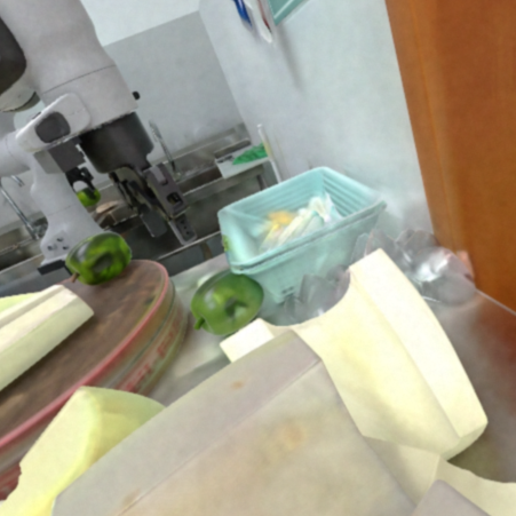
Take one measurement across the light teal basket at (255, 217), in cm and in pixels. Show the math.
True size ≈ 24.5 cm
Edge pixels: (223, 244), (360, 183)
Apparent size = sqrt((360 - 223)^2 + (244 - 183)^2) = 150 px
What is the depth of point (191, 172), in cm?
208.0
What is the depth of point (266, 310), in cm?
57.0
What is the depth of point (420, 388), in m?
0.307
